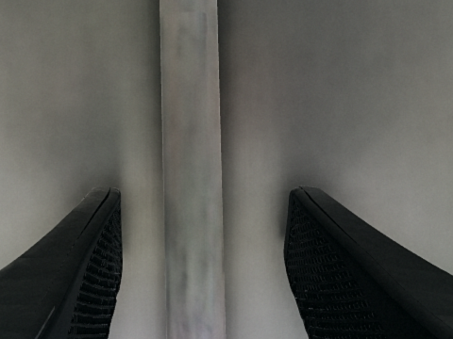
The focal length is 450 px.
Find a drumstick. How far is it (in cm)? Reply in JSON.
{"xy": [188, 25], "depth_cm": 10.3}
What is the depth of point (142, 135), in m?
0.115
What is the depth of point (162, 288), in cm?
11.4
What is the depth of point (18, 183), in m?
0.112
